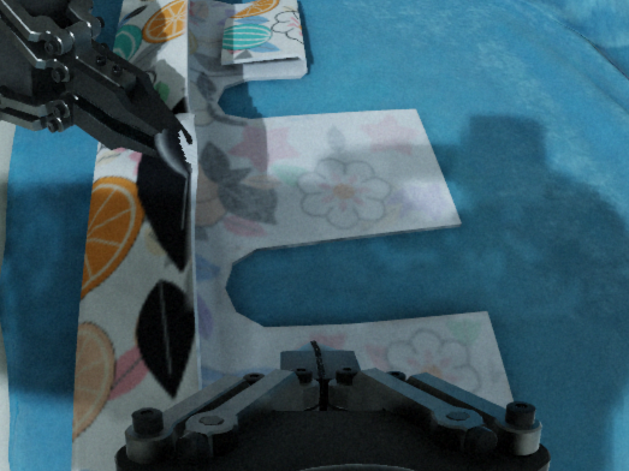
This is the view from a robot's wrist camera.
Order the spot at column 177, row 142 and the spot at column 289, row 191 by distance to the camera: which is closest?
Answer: The spot at column 177, row 142.
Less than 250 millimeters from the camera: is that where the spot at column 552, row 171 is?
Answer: Nope.
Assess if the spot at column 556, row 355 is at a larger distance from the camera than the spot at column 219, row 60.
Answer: Nope.
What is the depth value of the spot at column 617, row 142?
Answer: 352 millimeters.
